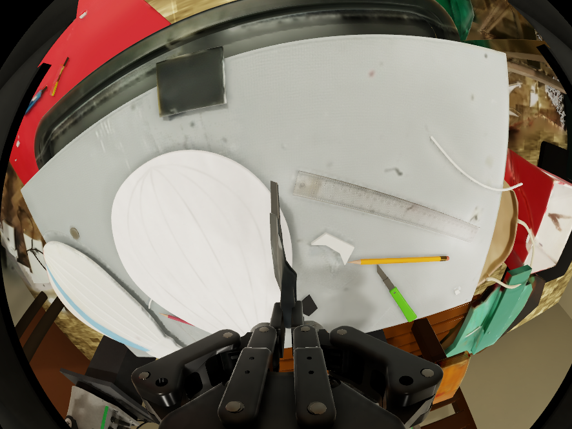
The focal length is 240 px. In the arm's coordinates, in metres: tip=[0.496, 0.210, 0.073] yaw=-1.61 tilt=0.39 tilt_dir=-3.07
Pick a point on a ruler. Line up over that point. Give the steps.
Ruler: at (327, 191)
Spot straight below the gripper: (285, 217)
Gap right in the picture ≈ 0.051 m
Gap up in the picture ≈ 0.033 m
Picture right, in the arm's axes = (cos(yaw), sin(yaw)) = (cos(-1.61), sin(-1.61)) = (-0.039, -0.999)
Picture up, in the arm's axes = (-sin(yaw), cos(yaw)) = (0.999, -0.039)
Move = gap right * picture right + gap up * picture up = 0.051 * (-0.039, -0.999) + 0.033 * (0.999, -0.039) = (0.031, -0.052) m
Goal = tip + move = (0.496, 0.210) + (0.031, -0.052) = (0.527, 0.158) m
Length of the move = sqrt(0.031^2 + (-0.052)^2) = 0.061 m
Lined up already (within 0.02 m)? 0.061 >= 0.02, so no
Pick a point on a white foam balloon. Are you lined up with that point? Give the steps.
White foam balloon: at (104, 300)
Spot straight below the gripper: (285, 217)
Gap right in the picture ≈ -0.344 m
Gap up in the picture ≈ -0.123 m
Picture right, in the arm's axes = (cos(yaw), sin(yaw)) = (cos(-1.61), sin(-1.61)) = (-0.039, -0.999)
Picture up, in the arm's axes = (-sin(yaw), cos(yaw)) = (0.999, -0.039)
Move = gap right * picture right + gap up * picture up = -0.344 * (-0.039, -0.999) + (-0.123) * (0.999, -0.039) = (-0.109, 0.348) m
Goal = tip + move = (0.496, 0.210) + (-0.109, 0.348) = (0.387, 0.558) m
Length of the move = sqrt((-0.109)^2 + 0.348^2) = 0.365 m
Lined up (within 0.02 m)? 0.365 >= 0.02, so no
